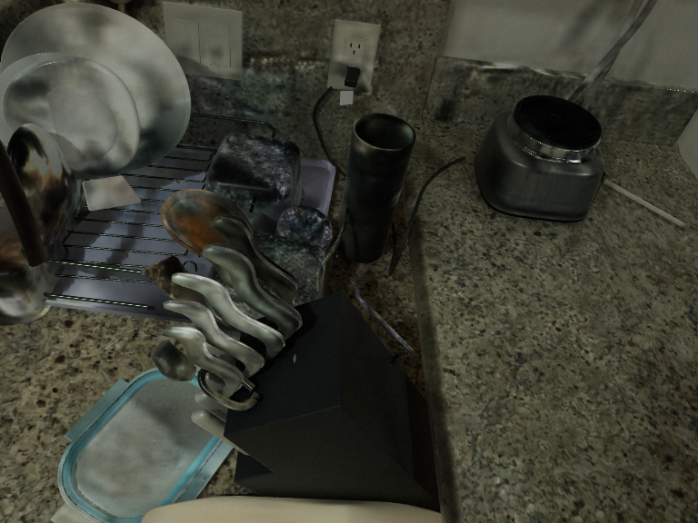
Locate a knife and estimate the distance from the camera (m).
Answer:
(223, 304), 0.493 m

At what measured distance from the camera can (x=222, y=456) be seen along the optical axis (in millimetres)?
657

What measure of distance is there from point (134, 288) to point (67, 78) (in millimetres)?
281

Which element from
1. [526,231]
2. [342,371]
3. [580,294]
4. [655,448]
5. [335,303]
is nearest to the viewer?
[342,371]

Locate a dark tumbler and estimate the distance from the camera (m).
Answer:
[373,214], 0.825 m

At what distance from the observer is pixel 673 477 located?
23.54 inches

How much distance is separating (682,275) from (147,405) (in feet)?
2.36

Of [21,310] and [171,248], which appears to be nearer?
[21,310]

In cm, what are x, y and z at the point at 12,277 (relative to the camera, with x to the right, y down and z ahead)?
(-39.7, 1.9, 69.6)

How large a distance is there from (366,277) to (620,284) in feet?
1.14

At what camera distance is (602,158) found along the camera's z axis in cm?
83.0

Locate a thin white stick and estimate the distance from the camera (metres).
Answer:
(621, 190), 0.925 metres

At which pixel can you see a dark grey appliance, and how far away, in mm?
[563, 157], 798 mm

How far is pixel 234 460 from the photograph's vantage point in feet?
2.18

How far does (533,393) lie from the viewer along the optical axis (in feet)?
2.12

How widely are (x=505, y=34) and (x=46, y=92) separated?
0.66m

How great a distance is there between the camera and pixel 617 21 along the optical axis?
2.956 feet

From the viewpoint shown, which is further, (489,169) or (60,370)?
(489,169)

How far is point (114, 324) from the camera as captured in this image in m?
0.77

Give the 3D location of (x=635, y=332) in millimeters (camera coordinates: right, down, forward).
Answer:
(353, 88, 727)

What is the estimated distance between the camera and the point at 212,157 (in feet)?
3.36
